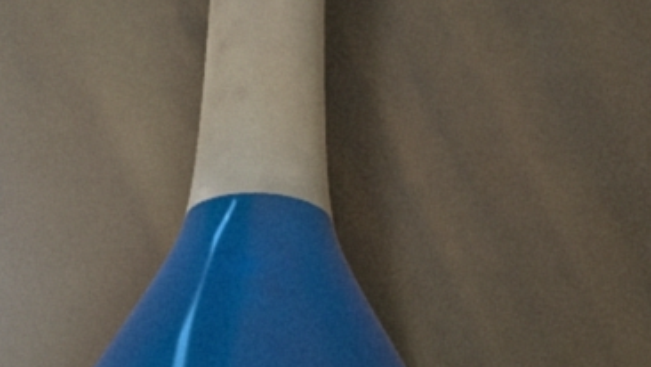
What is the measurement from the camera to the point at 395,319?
127mm

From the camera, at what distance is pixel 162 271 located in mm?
99

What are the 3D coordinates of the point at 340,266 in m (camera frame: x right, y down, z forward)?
(0.001, 0.007, 0.100)

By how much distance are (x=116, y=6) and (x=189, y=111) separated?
0.053 ft

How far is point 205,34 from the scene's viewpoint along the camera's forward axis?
13.6cm

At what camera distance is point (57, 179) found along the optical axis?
0.421ft

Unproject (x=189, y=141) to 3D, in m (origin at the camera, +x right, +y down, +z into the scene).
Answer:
(-0.016, -0.005, 0.131)

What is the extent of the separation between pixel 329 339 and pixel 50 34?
6.2cm

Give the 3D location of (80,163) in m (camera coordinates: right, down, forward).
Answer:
(-0.028, -0.002, 0.129)

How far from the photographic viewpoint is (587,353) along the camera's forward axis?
127 millimetres

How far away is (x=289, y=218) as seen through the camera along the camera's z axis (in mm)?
100

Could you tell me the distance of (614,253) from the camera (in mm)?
131

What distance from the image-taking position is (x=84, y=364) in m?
0.122

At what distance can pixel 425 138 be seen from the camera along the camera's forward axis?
5.27 inches
